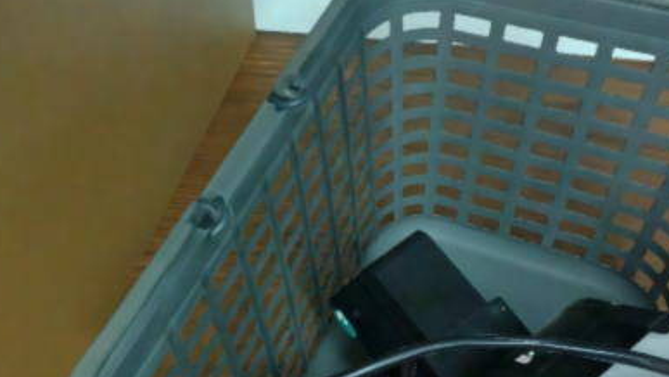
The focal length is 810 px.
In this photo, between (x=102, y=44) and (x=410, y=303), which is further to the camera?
(x=102, y=44)

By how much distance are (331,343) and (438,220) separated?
0.148m

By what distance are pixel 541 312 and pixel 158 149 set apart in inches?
14.25

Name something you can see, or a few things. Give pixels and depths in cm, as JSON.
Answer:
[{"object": "grey plastic basket", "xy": [156, 303], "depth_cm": 38.5}]

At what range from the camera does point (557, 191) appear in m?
0.643

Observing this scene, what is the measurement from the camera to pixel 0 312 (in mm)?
524

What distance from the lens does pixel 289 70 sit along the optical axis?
485 millimetres

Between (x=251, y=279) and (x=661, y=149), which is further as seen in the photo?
(x=661, y=149)

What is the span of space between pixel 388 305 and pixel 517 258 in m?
0.338

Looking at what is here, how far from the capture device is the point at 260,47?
94.4 cm

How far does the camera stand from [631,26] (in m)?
0.535

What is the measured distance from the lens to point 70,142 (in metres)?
0.577

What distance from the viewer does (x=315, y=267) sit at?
57.7 centimetres

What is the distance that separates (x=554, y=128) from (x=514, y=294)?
23.3 cm

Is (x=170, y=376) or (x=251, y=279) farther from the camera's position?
(x=251, y=279)

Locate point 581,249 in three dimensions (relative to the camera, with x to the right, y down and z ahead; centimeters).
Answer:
(21.7, 5.5, 74.3)

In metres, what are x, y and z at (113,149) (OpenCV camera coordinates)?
(-0.181, -0.032, 0.648)

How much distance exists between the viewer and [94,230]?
2.098ft
